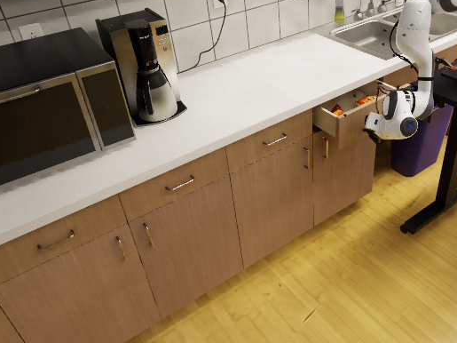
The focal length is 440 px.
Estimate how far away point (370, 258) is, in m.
2.213
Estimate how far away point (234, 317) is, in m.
1.975
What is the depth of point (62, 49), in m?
1.512
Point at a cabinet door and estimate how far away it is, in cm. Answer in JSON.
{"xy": [185, 262], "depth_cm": 181.8}
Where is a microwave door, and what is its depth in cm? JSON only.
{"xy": [55, 131], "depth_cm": 140.0}
